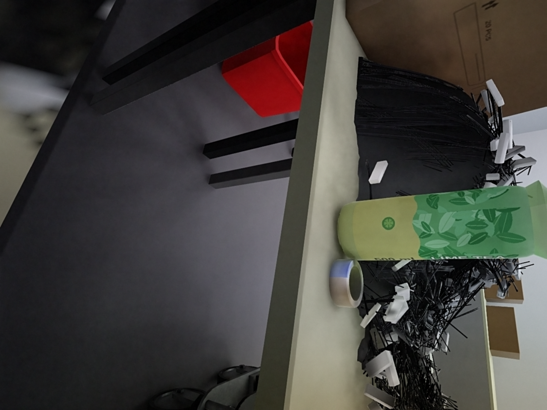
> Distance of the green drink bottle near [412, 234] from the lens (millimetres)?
around 291mm
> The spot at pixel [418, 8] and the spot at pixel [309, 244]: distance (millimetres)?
around 344mm
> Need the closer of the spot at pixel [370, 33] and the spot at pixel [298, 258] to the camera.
the spot at pixel [298, 258]
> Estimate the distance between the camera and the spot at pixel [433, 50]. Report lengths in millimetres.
around 474mm
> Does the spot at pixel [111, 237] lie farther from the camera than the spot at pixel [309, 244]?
yep
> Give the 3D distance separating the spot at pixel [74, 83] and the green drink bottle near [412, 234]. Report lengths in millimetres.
around 932mm
